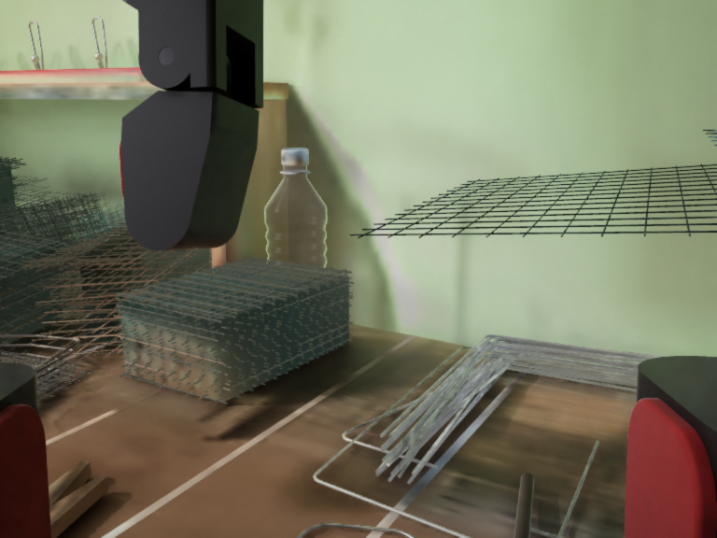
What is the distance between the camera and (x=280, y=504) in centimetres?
30.6

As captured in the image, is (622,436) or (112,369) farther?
(112,369)

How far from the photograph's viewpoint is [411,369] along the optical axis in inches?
18.16

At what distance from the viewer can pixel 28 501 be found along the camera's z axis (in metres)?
0.105

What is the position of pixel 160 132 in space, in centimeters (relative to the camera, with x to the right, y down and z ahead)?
(-6.7, -4.6, 23.2)

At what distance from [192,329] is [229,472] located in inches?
4.04

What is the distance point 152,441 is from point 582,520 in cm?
21.7

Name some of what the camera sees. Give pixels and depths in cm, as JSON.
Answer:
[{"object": "screwdriver", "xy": [521, 518], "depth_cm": 27.7}, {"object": "small clear bottle", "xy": [297, 238], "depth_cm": 51.0}]

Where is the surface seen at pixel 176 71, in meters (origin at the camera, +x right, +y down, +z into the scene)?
(-0.060, -0.065, 0.227)

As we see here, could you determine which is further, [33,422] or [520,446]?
[520,446]

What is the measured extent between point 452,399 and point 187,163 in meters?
0.211

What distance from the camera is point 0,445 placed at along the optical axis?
0.095 metres

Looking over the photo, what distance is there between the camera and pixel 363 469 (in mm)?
336

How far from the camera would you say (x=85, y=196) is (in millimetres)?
640

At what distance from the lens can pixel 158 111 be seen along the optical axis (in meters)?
0.232

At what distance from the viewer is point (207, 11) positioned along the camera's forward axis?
22.3cm

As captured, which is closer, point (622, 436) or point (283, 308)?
point (622, 436)

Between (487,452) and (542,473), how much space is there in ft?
0.100
